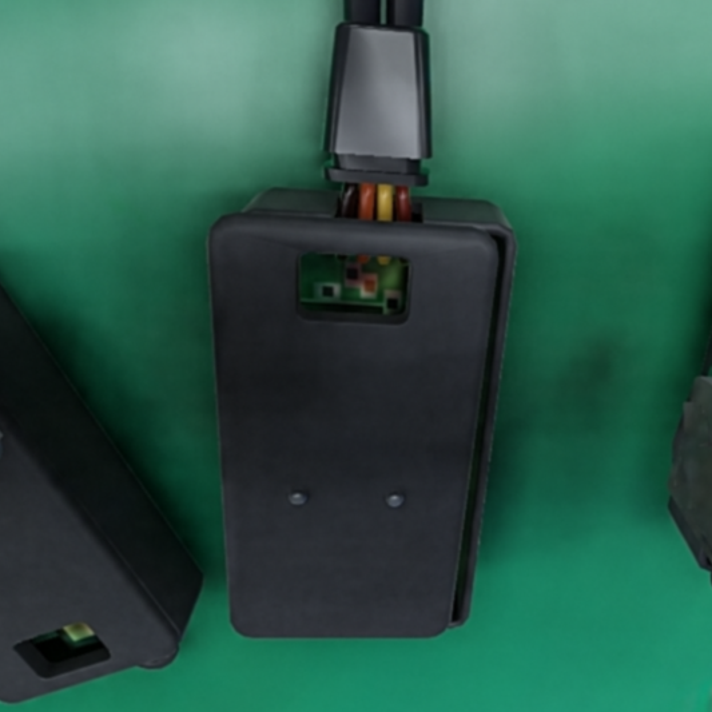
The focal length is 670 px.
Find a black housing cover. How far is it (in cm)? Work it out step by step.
Position in the image: (400, 393)
Edges: (217, 424), (476, 424)
Span in pixels = 476 - 217 = 259 px
True span ~ 3.5 cm
Depth = focal length * true span / span in pixels = 670 * 3.5 / 259 = 9.1 cm
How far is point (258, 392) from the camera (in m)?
0.086
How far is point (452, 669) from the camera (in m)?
0.136
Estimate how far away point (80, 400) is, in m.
0.105
